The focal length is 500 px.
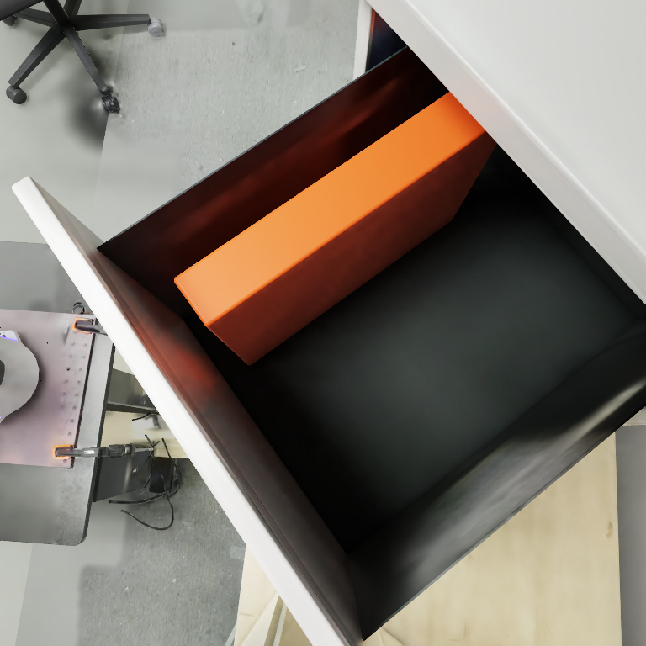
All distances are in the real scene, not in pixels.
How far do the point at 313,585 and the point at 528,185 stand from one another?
0.508 metres

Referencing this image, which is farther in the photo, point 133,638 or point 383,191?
point 133,638

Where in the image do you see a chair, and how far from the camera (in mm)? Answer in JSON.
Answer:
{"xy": [7, 6], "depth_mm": 1620}

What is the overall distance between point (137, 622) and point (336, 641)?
1727mm

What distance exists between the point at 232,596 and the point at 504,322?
1499 millimetres

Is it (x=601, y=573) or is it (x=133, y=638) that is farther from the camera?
(x=133, y=638)

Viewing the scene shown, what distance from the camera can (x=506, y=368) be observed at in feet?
1.860

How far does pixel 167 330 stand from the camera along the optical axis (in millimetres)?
417

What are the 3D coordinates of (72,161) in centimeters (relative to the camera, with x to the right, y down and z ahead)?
(-100.8, -65.2, 201.5)

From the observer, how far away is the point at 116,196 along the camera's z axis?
77.95 inches

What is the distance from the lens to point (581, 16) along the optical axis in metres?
0.298

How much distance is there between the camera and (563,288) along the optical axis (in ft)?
1.928

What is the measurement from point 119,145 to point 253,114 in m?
0.557

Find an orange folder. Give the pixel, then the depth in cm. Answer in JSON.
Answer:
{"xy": [366, 199], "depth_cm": 38.2}

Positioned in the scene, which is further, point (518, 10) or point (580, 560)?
point (580, 560)

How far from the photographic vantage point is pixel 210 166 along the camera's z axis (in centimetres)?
200.7

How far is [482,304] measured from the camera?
1.914 feet

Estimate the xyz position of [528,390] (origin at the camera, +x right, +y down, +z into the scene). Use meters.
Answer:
(0.231, 0.076, 0.561)

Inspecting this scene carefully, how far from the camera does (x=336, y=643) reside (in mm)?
253
